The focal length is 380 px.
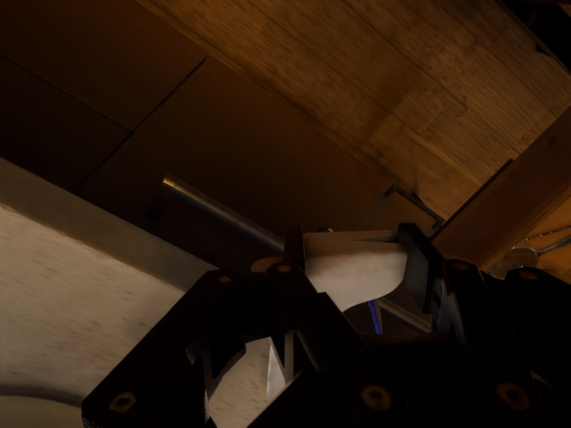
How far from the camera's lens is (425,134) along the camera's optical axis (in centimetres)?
114.0

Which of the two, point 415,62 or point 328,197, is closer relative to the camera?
point 328,197

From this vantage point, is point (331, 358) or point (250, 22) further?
point (250, 22)

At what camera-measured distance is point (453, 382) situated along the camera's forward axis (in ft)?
0.27

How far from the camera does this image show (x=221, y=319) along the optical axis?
4.61 inches

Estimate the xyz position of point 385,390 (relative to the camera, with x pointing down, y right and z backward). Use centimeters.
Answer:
(3.3, 1.8, -7.1)

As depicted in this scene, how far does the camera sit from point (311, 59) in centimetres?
101.9

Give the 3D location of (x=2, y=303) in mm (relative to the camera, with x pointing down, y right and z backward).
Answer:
(51, -160, -216)

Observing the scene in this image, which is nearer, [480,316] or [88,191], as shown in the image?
[480,316]

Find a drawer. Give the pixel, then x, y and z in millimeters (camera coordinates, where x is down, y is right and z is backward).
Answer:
[425,217], at (8, 368, -1007)

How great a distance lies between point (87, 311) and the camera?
0.728ft

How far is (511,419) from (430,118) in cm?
116.2

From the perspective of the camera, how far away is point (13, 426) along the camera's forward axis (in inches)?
8.77

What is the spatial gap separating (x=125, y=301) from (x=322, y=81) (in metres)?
0.95

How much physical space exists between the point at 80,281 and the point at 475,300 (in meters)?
0.20

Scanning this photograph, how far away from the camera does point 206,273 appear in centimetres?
12.0

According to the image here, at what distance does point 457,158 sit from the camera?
3.882 ft

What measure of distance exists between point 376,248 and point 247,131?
478mm
